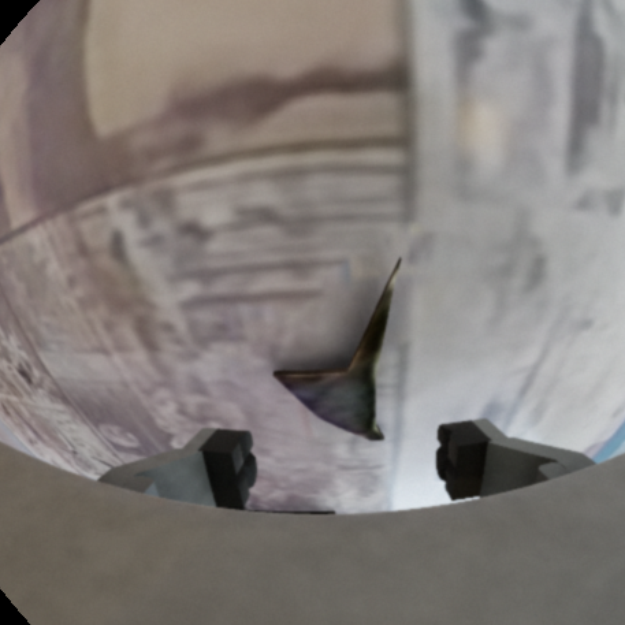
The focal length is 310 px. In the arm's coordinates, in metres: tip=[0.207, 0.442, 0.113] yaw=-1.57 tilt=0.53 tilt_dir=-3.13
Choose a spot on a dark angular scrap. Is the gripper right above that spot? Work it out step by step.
Dark angular scrap: pixel (343, 393)
Going straight down, the gripper lands at: (343, 397)
Error right in the image ≈ 0.001 m
Error up in the image ≈ 0.002 m
Image right, in the arm's axes = (cos(yaw), sin(yaw)) = (cos(-1.57), sin(-1.57)) = (0.001, -1.000)
Image up, in the arm's axes = (-sin(yaw), cos(yaw)) = (1.000, 0.001)
Move = error right * image right + error up * image up = 0.001 * (0.001, -1.000) + 0.002 * (1.000, 0.001) = (0.002, -0.001) m
Goal = tip + move = (0.207, 0.442) + (0.002, -0.001) = (0.209, 0.441) m
Distance to move = sqrt(0.002^2 + (-0.001)^2) = 0.002 m
Lined up (within 0.02 m)? 0.002 < 0.02, so yes
